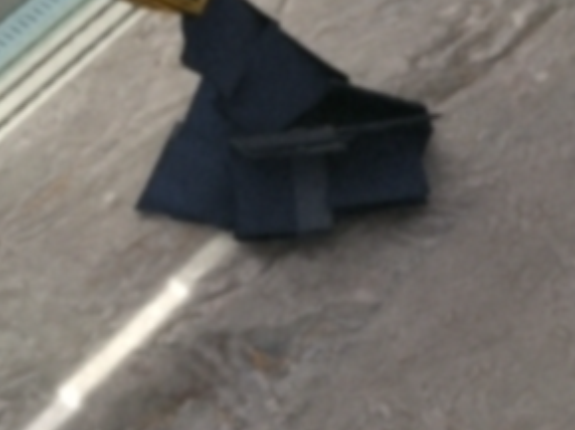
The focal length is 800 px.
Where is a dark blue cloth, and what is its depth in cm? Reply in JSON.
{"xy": [261, 176], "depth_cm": 63.0}
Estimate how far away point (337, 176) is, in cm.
63.0
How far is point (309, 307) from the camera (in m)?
0.610
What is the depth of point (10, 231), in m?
0.709
